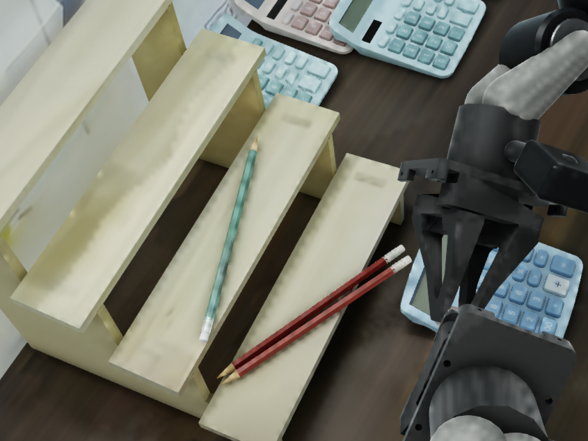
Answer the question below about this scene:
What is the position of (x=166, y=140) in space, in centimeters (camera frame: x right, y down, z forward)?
(-11.0, -6.9, 79.5)

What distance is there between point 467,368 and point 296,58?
638 mm

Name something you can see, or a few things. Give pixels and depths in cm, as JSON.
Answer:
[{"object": "red pencil", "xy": [282, 345], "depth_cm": 79.9}, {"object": "teal green pencil", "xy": [232, 233], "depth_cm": 80.0}, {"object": "light teal calculator", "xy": [403, 10], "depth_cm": 106.1}, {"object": "light wooden tiered shelf", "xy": [159, 362], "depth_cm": 74.9}]

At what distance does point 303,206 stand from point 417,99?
18.3 centimetres

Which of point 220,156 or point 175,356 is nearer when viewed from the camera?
point 175,356

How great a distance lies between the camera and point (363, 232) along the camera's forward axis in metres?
0.861

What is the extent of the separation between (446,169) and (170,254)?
0.435 meters

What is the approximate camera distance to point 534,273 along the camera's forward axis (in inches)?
34.04

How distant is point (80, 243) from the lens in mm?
749

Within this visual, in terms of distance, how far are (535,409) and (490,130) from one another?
21.2cm

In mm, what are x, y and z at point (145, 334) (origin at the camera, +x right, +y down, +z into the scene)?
(-123, 94, 765)

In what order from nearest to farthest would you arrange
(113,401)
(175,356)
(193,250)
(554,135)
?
(175,356)
(193,250)
(113,401)
(554,135)

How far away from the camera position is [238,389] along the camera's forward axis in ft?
2.588

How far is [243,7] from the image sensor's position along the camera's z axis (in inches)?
42.50

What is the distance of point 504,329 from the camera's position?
468 millimetres

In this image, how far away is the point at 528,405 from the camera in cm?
44.4

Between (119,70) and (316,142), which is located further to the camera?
(316,142)

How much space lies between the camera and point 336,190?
0.893 m
